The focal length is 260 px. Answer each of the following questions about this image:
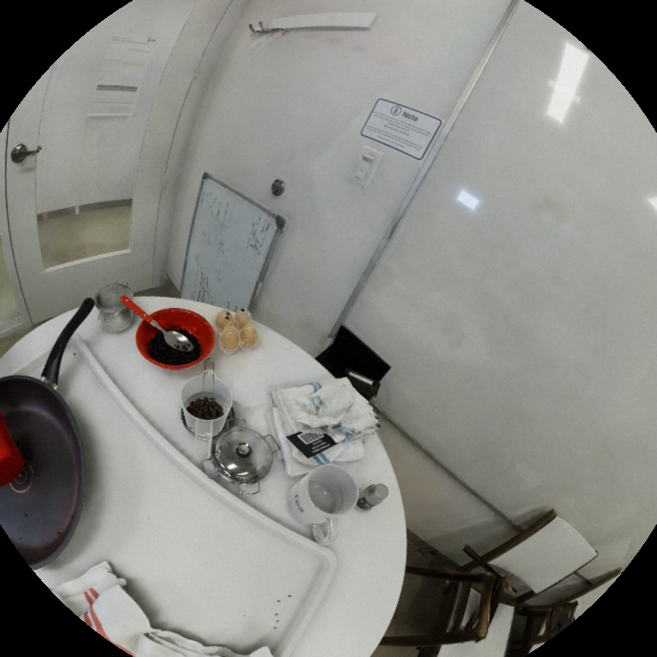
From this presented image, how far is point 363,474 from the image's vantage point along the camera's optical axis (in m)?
0.456

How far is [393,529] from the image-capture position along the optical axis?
379 mm

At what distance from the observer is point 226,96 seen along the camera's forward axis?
822mm

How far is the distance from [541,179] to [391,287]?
1.601ft

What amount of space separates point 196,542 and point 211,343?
360 mm

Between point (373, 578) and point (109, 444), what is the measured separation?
0.484m

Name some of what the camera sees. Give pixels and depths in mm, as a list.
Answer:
- white folded cloths (333, 404): 487 mm
- white mug (341, 492): 367 mm
- red bowl (206, 333): 509 mm
- clear cup (210, 429): 335 mm
- small whiteboard (239, 234): 956 mm
- pot lid (233, 448): 351 mm

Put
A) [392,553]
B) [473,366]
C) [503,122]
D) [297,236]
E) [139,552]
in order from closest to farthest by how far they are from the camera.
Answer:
[139,552] → [392,553] → [503,122] → [473,366] → [297,236]

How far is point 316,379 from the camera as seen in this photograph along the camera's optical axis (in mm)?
599

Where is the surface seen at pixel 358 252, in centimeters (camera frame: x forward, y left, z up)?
(73.2, -8.7, 21.7)

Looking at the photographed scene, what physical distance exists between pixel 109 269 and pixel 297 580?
173.6 cm

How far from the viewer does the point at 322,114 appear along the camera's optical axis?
2.084 ft

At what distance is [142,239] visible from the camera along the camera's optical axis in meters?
1.258

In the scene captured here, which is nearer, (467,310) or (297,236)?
(467,310)

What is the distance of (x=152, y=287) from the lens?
1552 mm

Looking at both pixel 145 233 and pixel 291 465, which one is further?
pixel 145 233

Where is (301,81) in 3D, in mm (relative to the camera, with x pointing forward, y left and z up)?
(623, 93, 852)

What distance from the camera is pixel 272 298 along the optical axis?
0.998m
